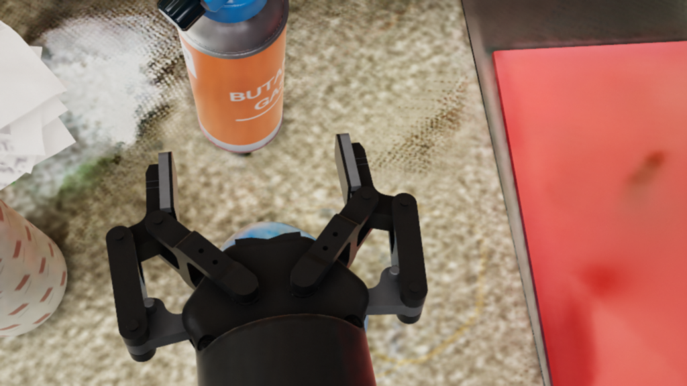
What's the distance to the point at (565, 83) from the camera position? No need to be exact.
59cm

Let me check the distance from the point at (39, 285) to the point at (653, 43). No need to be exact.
51cm

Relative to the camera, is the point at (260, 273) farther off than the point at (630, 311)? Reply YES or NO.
NO

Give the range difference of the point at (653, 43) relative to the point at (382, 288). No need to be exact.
27cm

